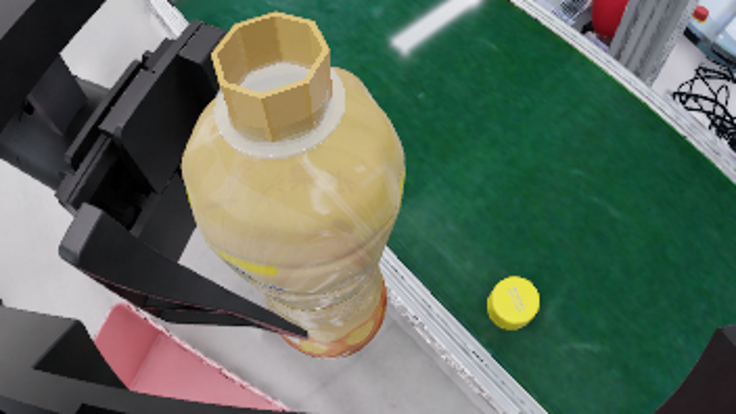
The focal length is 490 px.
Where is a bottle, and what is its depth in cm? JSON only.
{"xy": [308, 128], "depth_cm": 10.8}
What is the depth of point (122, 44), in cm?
70.1
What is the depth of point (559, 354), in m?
0.297
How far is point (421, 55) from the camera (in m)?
0.412
